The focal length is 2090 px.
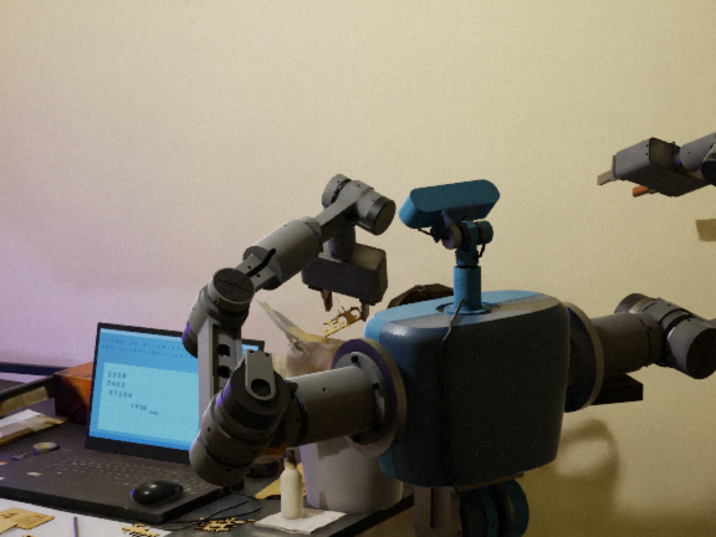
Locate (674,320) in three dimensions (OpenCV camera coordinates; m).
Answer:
(0.484, 0.079, 3.189)

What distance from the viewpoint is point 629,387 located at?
312.1 cm

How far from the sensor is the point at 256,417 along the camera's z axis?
272.4 cm

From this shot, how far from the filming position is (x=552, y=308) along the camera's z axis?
9.818 feet

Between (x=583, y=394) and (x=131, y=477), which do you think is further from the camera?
(x=131, y=477)

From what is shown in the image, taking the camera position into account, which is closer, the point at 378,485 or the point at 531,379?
the point at 531,379

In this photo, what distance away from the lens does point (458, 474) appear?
9.606ft

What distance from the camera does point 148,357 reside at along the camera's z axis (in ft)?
12.357

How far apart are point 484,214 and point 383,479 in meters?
0.634

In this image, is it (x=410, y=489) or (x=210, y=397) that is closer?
(x=210, y=397)

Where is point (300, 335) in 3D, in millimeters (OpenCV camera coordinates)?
(-97, 112, 3514)

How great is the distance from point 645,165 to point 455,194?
17.27 inches

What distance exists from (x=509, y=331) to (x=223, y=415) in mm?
443

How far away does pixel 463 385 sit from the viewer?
2902 mm

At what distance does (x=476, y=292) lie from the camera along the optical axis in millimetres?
2977

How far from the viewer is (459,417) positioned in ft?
9.545

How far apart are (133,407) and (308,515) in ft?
1.575
